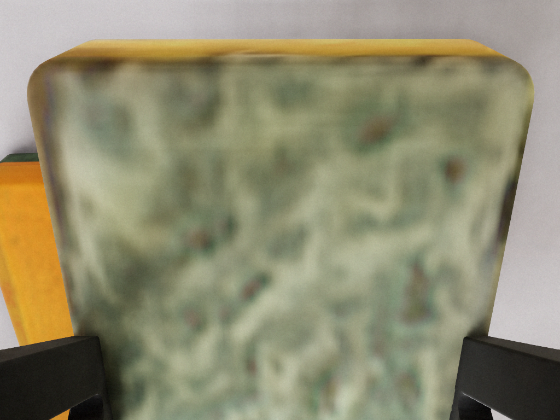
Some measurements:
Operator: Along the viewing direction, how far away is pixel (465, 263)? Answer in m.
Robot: The camera is 0.088 meters from pixel (465, 263).
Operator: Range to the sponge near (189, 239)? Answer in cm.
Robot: Around 8.7 centimeters.
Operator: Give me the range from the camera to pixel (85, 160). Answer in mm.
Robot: 81 millimeters from the camera.
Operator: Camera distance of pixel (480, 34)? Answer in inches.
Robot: It's 5.5 inches away.
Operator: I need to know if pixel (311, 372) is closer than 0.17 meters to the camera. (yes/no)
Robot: Yes.
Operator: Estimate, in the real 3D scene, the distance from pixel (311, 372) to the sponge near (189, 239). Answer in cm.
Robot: Around 3.3 centimeters, point to point.
